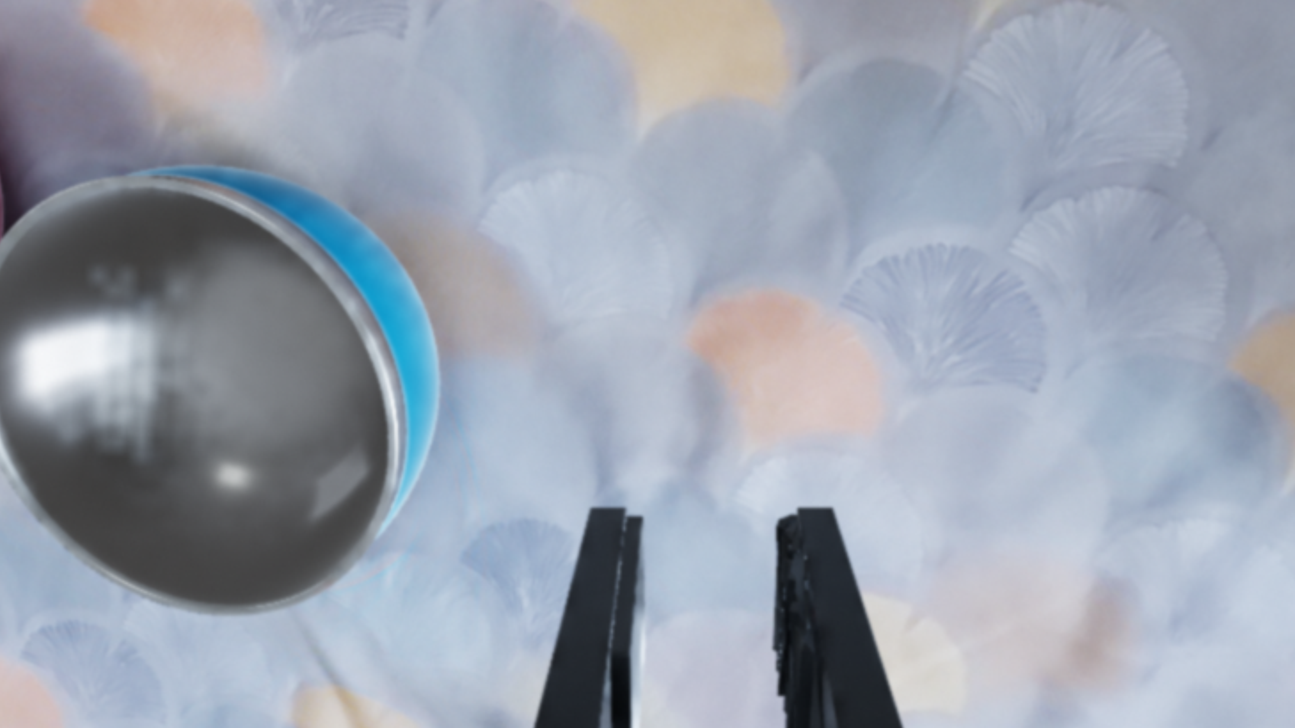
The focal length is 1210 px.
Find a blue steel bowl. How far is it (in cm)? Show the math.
Pixel: (174, 430)
Endpoints: (203, 165), (203, 614)
Apparent span = 614 − 165 = 449 px
Physical span ≈ 12.6 cm
Distance from the camera = focal length × physical span ÷ apparent span = 1210 × 12.6 ÷ 449 = 34.0 cm
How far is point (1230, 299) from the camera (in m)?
0.319
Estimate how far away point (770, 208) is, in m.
0.334
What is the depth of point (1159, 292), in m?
0.322
